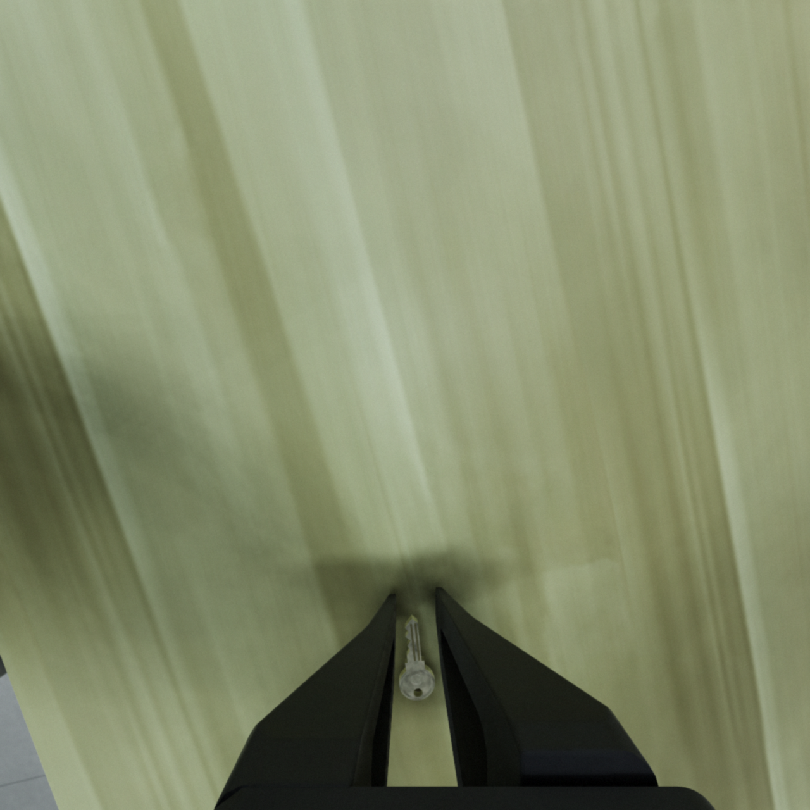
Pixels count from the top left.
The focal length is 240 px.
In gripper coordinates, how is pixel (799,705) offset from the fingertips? right 0.186 metres, down 0.056 metres and forward 0.011 metres
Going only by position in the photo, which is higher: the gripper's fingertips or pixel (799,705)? the gripper's fingertips
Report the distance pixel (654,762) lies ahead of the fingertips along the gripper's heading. 0.013 metres
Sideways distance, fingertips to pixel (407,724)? left 0.004 metres
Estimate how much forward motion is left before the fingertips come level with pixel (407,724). 0.007 metres
